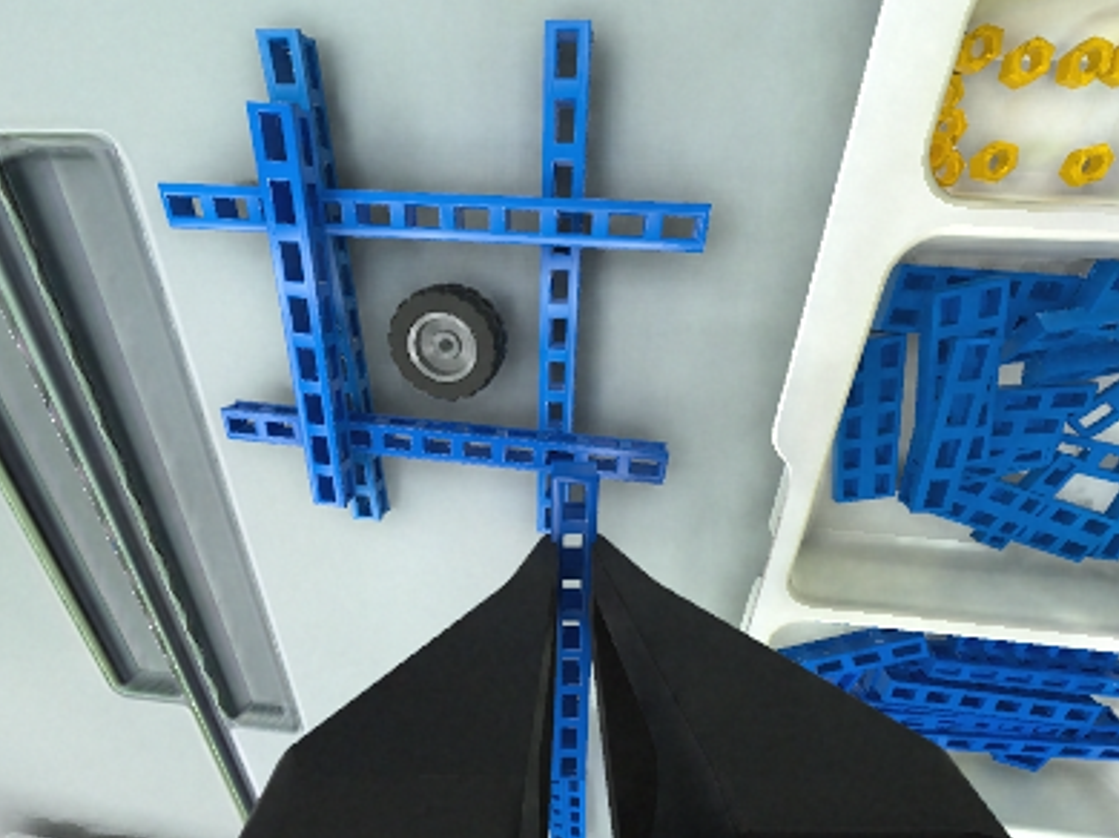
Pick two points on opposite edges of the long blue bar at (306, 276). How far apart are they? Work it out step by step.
Real size ≈ 9.6 cm
Edge pixels: (277, 103), (345, 507)
Size in pixels = √((345 - 277)² + (507 - 103)²) = 410 px
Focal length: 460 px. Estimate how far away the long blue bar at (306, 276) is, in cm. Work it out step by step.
Depth = focal length × real size / size in pixels = 460 × 9.6 / 410 = 10.8 cm
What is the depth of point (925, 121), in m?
0.080
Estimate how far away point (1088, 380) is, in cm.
11.7
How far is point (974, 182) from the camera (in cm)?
10.2
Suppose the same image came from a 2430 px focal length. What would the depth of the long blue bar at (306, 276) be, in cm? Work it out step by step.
Depth = focal length × real size / size in pixels = 2430 × 9.6 / 410 = 56.9 cm
